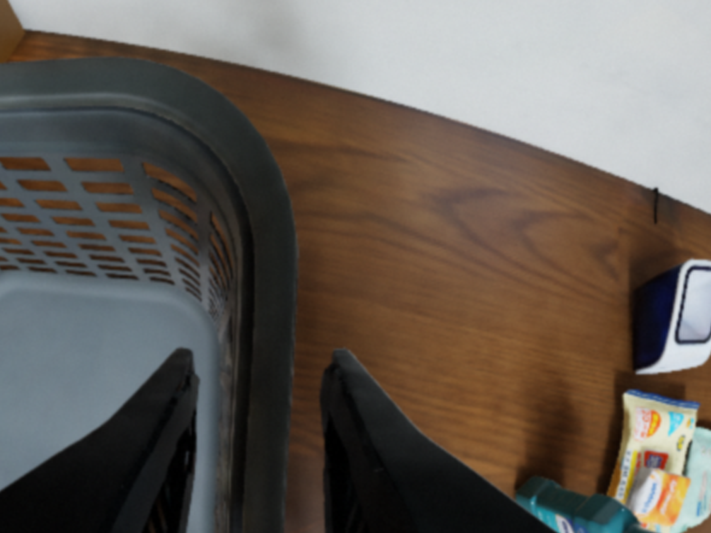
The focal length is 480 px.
### Where along the depth axis is the surface at (585, 438), counting from the camera, in centimeters? Digits only.
44.7

### Where along the depth axis is the grey plastic basket at (40, 351), counting from the camera, in centimeters? Digits only.
33.3

### Where along the depth axis is the orange tissue pack at (669, 492), counting from the camera, in centimeters? Digits only.
37.9

### Where along the depth axis is the surface at (129, 128), counting from the camera, in centimeters? Digits only.
15.1

### Where along the depth axis is the surface at (45, 45), counting from the camera, in centimeters? Digits only.
41.6

### Where along the depth axis is the surface at (199, 125), counting from the camera, in centimeters? Digits only.
14.0

### How long would a straight line from the grey plastic basket at (40, 351) to the orange tissue pack at (669, 492) be, in centimeters? Digits only.
60.4

### Compute the norm of the vector from the surface at (45, 45) to the surface at (585, 438). In centimeters, please. Digits only.
73.3

